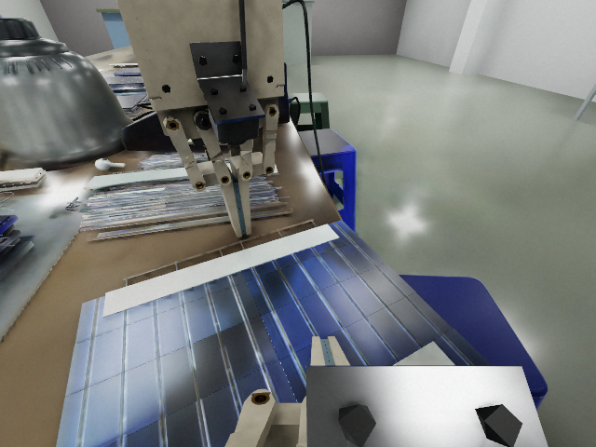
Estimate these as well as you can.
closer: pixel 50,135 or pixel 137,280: pixel 137,280
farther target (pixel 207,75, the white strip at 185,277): the white strip at 185,277
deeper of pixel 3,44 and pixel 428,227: pixel 428,227
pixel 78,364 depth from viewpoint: 15.0 centimetres
